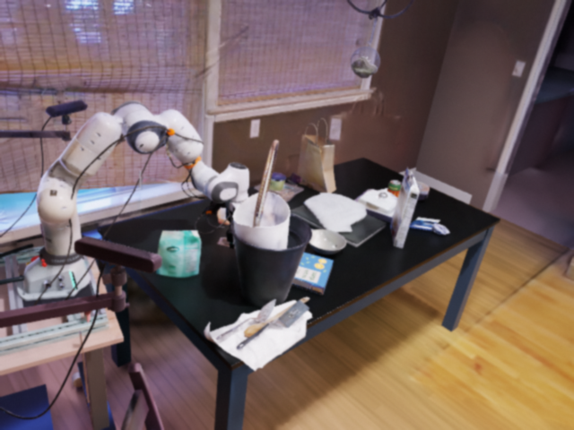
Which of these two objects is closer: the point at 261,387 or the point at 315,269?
the point at 315,269

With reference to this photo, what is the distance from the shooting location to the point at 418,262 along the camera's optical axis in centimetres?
205.4

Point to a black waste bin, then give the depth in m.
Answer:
[266, 276], 1.582 m

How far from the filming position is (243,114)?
2993 millimetres

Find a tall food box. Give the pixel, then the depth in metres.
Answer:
(399, 218), 2.130 metres

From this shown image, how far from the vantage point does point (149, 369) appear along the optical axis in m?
2.338

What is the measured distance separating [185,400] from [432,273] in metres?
1.955

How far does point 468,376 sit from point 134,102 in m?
2.151

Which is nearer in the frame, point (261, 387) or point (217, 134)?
point (261, 387)

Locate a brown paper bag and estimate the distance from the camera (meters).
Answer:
[310,167], 2.515 meters

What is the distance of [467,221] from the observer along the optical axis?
8.070ft

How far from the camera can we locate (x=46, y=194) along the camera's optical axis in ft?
4.527

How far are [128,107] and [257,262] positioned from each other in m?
0.625

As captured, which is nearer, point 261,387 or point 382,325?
point 261,387

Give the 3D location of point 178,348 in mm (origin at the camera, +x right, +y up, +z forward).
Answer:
(-564, -694, 2478)

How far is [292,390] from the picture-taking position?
7.637 ft

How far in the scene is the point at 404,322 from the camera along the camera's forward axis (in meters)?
2.870

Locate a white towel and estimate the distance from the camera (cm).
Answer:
(340,216), 223.6 cm

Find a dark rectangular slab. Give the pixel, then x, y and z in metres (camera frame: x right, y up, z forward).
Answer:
(368, 222), at (0.385, -0.036, 2.274)

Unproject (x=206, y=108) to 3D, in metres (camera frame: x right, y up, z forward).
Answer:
(-0.469, 0.621, 2.800)

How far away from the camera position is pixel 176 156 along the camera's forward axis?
5.150 feet

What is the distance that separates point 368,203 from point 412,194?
38.4 centimetres
